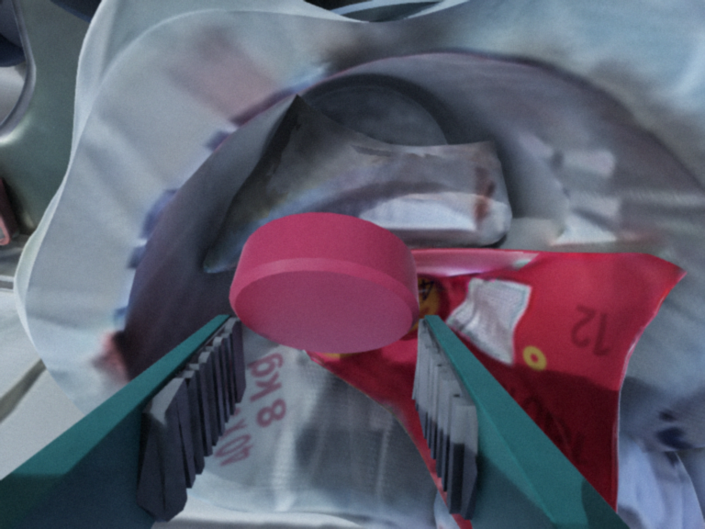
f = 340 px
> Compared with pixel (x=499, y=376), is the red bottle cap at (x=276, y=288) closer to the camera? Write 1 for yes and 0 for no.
1
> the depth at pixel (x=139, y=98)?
Maybe 6.8 cm.
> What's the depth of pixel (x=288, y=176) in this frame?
15.4 cm.
